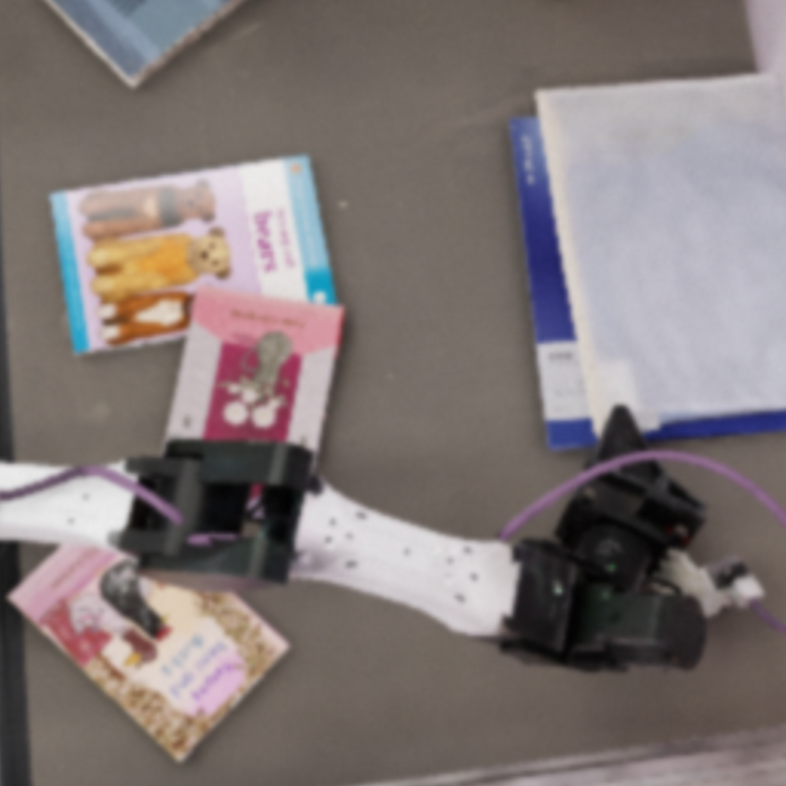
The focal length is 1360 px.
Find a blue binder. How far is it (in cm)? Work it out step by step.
Pixel: (544, 253)
Edge pixels: (526, 116), (574, 448)
Apparent size = √((574 − 526)² + (448 − 116)²) = 335 px
Physical size ≈ 31.5 cm
Depth = focal length × physical size / apparent size = 1360 × 31.5 / 335 = 127.9 cm
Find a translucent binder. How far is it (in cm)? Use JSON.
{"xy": [692, 271], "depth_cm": 122.3}
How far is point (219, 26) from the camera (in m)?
1.26
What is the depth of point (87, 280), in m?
1.19
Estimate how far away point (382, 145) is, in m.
1.24
